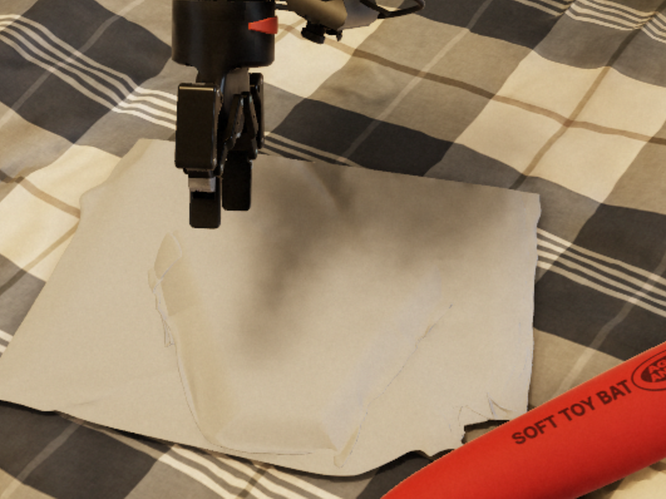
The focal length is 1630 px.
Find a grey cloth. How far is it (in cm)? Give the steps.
Location: (418, 277)
Opposite edges: (47, 280), (532, 348)
Apparent size = √((532 − 47)² + (348 − 280)²) = 490 px
True size ≈ 41.3 cm
Distance from the camera = focal length × true size / apparent size = 1630 × 41.3 / 490 = 137.4 cm
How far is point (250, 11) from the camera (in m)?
1.145
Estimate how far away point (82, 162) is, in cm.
149.0
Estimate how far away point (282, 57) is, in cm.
157.0
